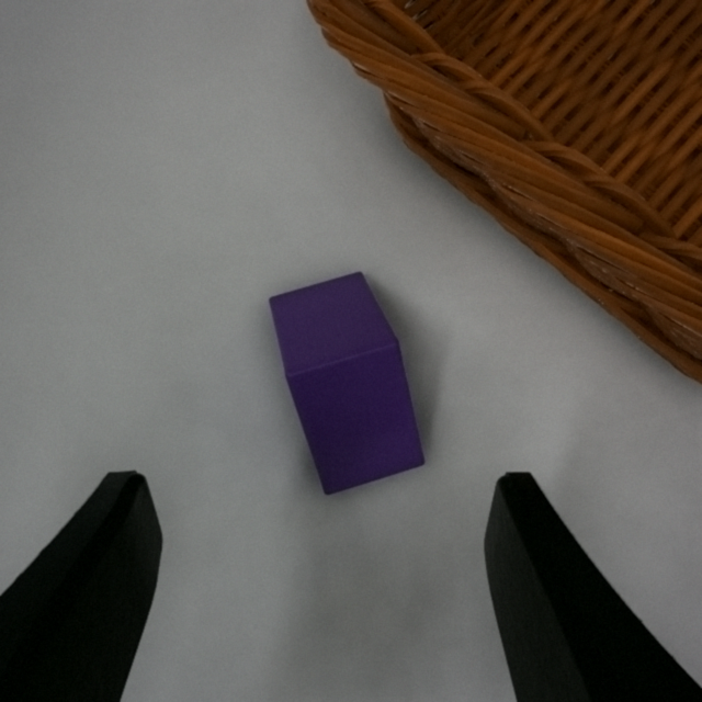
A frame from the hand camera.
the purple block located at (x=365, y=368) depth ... 139 millimeters
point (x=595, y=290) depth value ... 154 millimeters
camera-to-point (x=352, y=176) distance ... 177 millimeters
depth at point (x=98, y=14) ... 191 millimeters
